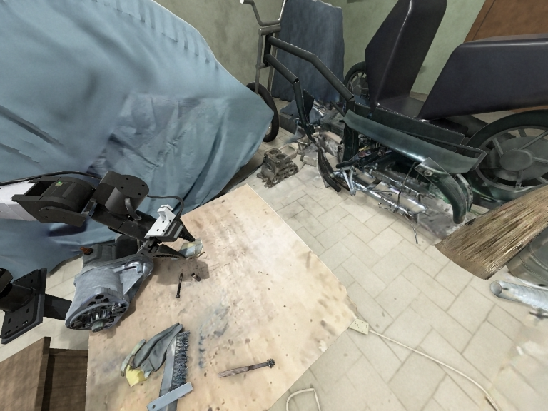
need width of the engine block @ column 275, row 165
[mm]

341

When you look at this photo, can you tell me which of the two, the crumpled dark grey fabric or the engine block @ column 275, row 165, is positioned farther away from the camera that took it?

engine block

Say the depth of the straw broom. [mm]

803

